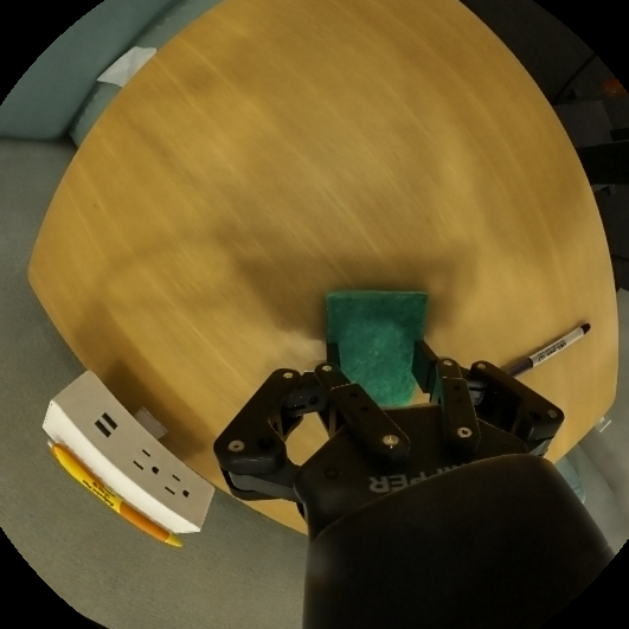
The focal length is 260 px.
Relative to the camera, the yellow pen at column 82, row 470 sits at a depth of 11.6 centimetres.
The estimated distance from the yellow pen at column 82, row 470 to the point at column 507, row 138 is 38.9 centimetres.
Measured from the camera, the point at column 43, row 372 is 19.4 centimetres away.
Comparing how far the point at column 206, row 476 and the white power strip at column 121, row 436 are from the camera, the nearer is the white power strip at column 121, row 436.
